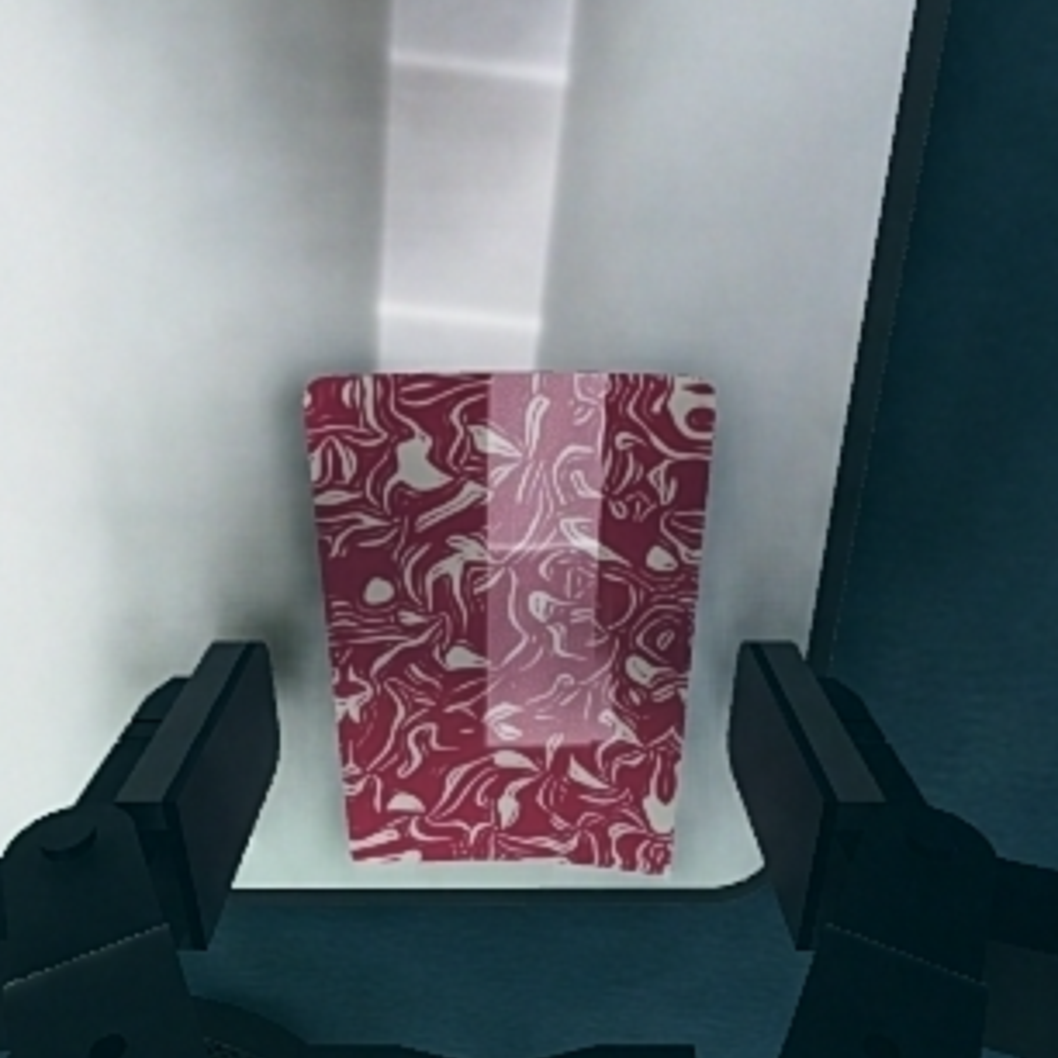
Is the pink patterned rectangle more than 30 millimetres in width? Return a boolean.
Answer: true
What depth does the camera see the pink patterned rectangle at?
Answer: 135 millimetres
